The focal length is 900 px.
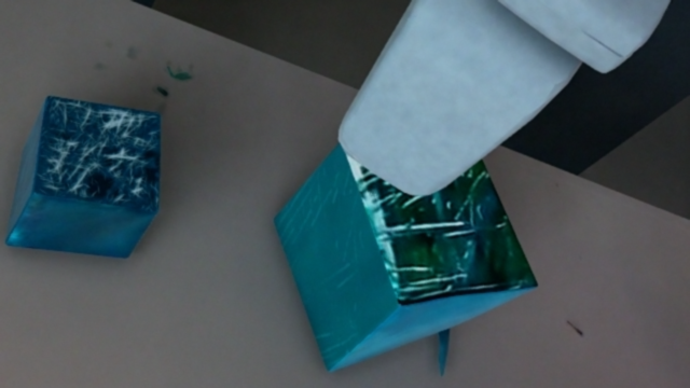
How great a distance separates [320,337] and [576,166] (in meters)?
0.605

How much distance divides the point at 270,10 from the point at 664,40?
0.911m

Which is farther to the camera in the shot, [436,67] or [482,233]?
[482,233]

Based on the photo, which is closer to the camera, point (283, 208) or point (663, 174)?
point (283, 208)

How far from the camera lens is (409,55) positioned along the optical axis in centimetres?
26.0

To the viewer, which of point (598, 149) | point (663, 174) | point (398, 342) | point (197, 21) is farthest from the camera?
point (663, 174)

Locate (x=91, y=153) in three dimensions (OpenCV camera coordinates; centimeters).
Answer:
(-11.4, -1.8, 40.4)

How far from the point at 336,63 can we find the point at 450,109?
137.7 cm

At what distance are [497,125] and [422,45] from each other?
0.108 feet

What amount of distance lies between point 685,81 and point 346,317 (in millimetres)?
562

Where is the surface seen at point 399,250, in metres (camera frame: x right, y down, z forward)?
(0.026, 0.027, 0.421)

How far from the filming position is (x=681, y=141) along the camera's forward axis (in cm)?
200.4

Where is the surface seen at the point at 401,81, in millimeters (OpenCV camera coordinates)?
(17, -33, 265)

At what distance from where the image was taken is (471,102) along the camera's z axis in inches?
10.34

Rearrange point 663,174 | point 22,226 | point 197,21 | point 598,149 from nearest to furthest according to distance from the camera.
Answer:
point 22,226 < point 598,149 < point 197,21 < point 663,174

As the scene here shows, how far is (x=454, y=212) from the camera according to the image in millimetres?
448

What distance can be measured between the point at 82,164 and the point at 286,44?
121.6 centimetres

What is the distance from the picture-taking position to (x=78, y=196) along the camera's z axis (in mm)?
391

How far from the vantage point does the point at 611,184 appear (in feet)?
5.983

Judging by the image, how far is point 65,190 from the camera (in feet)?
1.280

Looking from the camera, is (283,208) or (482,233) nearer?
(482,233)

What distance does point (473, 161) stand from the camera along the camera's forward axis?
0.903 ft

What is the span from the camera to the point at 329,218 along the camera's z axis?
0.452 m
